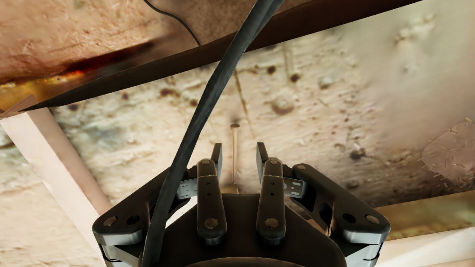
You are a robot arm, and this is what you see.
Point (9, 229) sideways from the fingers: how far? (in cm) Maybe 28.6 centimeters to the left.
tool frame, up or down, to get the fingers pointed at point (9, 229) Shift down.
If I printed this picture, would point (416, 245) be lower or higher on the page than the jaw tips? Point (416, 245) is lower in the picture.
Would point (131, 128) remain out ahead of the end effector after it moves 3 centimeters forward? no
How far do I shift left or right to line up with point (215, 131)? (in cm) Something like 2.5 centimeters to the left.
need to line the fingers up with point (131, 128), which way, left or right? Going by the photo, left.
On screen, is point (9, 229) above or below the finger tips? In the picture, point (9, 229) is below the finger tips.
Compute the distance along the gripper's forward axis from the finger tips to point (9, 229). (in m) 0.008 meters or so.
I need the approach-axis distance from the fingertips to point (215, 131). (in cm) Approx. 1.5 centimeters.
